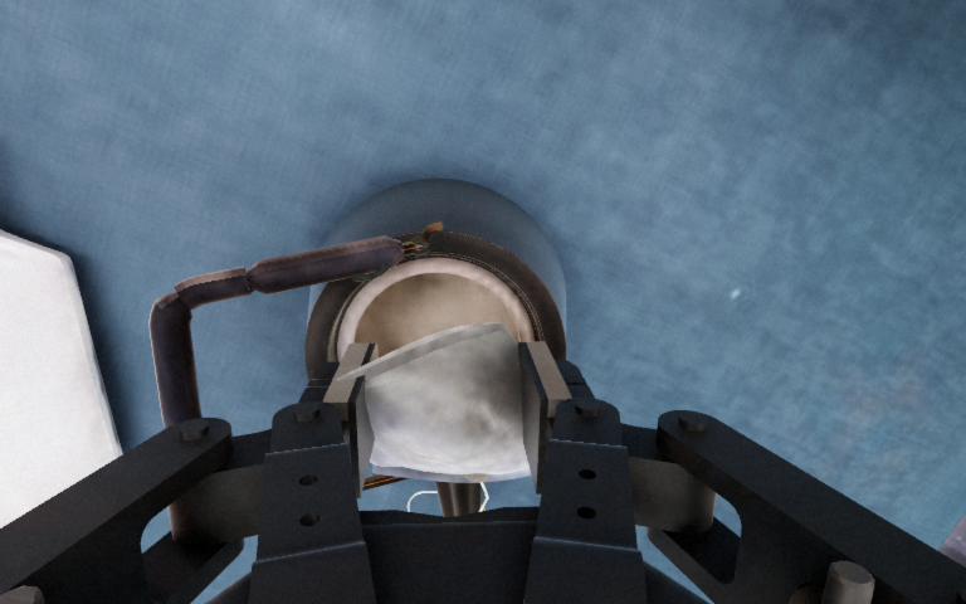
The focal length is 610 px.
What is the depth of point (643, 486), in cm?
11.1
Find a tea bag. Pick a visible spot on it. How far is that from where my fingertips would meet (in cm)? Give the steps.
Where the fingertips would meet: pixel (448, 386), depth ~ 15.5 cm
Tea bag: pixel (473, 397), depth ~ 14.3 cm
Ahead = object depth - fingertip depth = 14.3 - 15.5 = -1.2 cm
Right of the fingertips ~ 0.7 cm
Down from the fingertips ~ 0.1 cm
Straight-line distance = sqrt(ahead**2 + right**2 + down**2) = sqrt((-1.2)**2 + 0.7**2 + 0.1**2) = 1.4 cm
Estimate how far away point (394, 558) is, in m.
0.078
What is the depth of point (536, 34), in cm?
21.0
